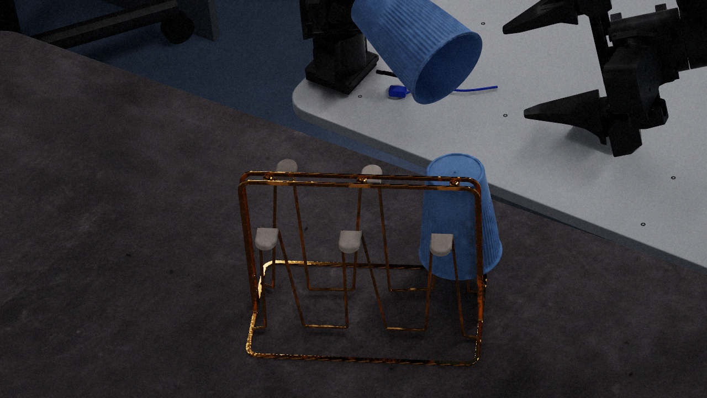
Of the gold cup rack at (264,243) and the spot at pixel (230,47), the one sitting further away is the spot at pixel (230,47).
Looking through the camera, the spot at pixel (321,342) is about 7 feet away.
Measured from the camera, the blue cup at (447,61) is 6 feet away.
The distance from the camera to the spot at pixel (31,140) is 8 feet.
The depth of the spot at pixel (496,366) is 7 feet.
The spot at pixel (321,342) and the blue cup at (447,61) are 1 foot apart.
